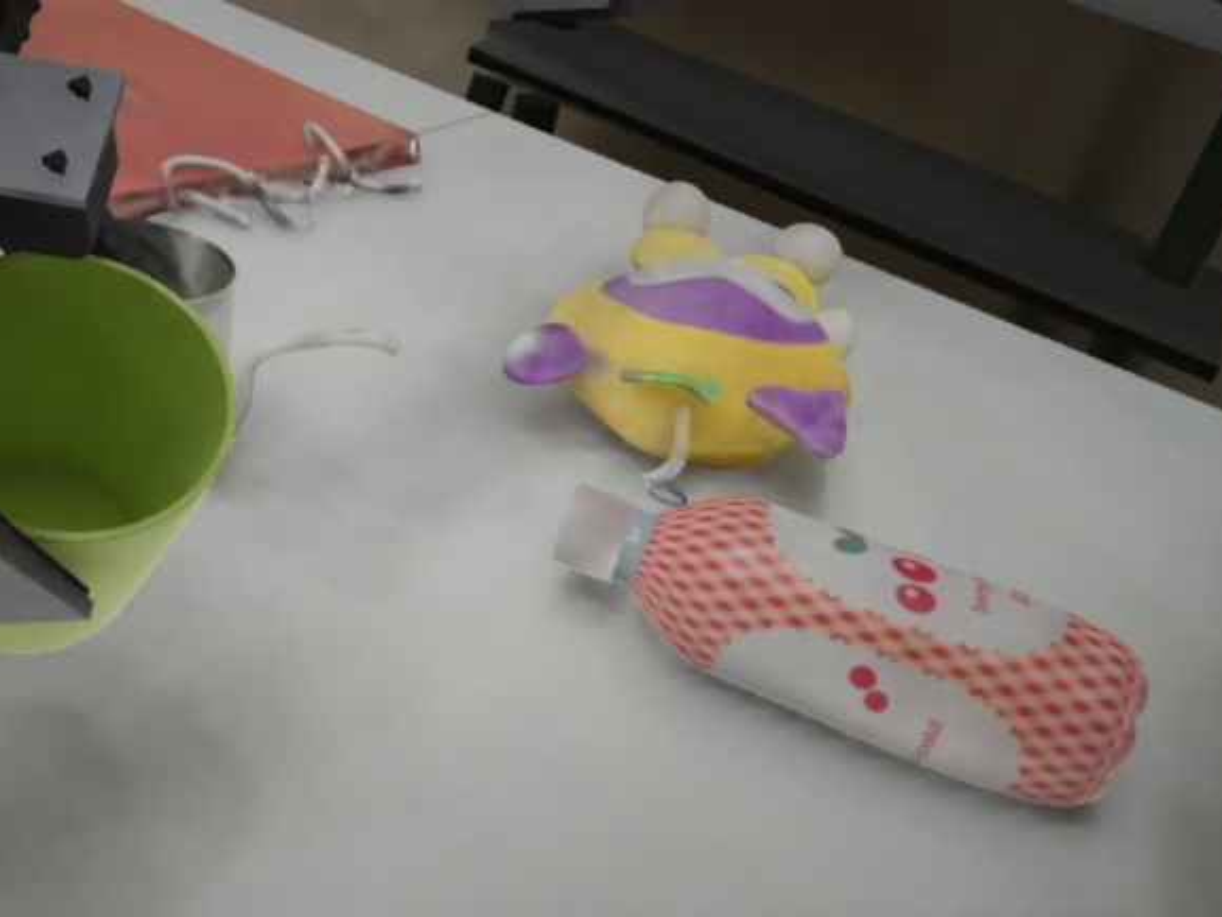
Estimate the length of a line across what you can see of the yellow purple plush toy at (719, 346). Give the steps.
True size ≈ 12.6 cm
Opposite edges: (629, 271), (844, 449)
Apparent size = sqrt((844 - 629)^2 + (449 - 271)^2) = 279 px
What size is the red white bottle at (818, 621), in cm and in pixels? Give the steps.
True size ≈ 17.9 cm
Opposite edges: (621, 547), (1134, 740)
Apparent size = sqrt((1134 - 621)^2 + (740 - 547)^2) = 548 px
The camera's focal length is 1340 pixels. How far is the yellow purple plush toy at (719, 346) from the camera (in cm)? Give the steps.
Distance from the camera = focal length * true size / apparent size = 1340 * 12.6 / 279 = 60.5 cm
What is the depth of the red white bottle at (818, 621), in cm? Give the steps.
Distance from the camera = focal length * true size / apparent size = 1340 * 17.9 / 548 = 43.8 cm
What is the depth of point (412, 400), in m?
0.60
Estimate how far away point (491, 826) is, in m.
0.40
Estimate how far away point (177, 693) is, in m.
0.41
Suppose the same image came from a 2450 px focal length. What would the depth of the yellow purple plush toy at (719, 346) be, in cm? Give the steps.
Distance from the camera = focal length * true size / apparent size = 2450 * 12.6 / 279 = 110.6 cm
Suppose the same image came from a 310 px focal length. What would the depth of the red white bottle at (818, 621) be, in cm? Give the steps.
Distance from the camera = focal length * true size / apparent size = 310 * 17.9 / 548 = 10.1 cm
